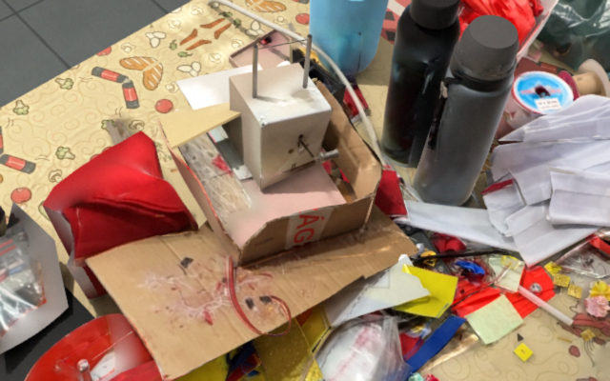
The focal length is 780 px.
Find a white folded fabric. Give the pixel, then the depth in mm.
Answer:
[565, 133], 914 mm

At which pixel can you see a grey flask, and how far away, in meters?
(462, 139), 0.817 meters

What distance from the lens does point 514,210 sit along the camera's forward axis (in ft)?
2.926

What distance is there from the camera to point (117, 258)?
2.474 feet

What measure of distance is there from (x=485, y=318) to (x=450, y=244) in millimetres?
90

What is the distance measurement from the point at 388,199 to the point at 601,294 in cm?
25.7

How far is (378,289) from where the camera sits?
2.631 ft

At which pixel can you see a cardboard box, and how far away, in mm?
(246,231), 793 mm

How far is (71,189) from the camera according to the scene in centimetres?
75.6

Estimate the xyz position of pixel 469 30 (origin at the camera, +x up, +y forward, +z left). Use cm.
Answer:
(15.3, 74.3, -15.8)

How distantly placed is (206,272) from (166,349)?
0.329 feet

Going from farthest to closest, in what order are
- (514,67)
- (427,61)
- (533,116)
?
(533,116), (427,61), (514,67)

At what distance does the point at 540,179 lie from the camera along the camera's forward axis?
898 millimetres

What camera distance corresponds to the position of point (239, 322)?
0.722 metres

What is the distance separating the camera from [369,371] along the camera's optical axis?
0.774m

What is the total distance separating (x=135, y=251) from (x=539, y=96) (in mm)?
509

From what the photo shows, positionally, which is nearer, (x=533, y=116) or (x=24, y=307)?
(x=24, y=307)

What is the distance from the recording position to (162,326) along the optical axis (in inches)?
27.50

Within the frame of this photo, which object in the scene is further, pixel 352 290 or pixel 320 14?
pixel 320 14

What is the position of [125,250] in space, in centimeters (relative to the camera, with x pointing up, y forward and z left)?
(-6.0, 76.5, 17.7)
